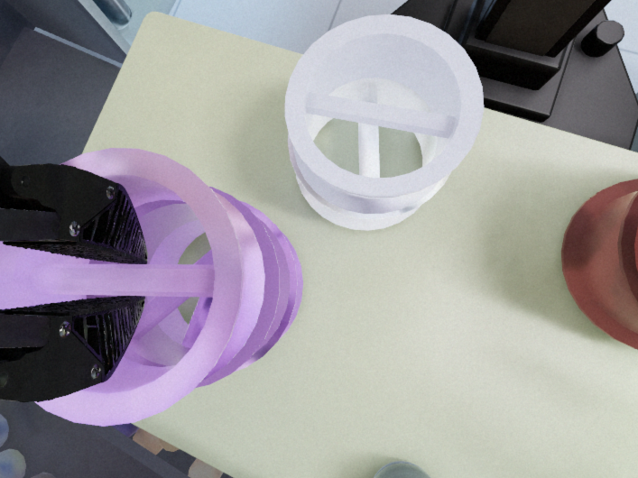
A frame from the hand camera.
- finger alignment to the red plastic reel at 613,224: 12 inches right; 2 inches up
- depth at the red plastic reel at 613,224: 12 inches
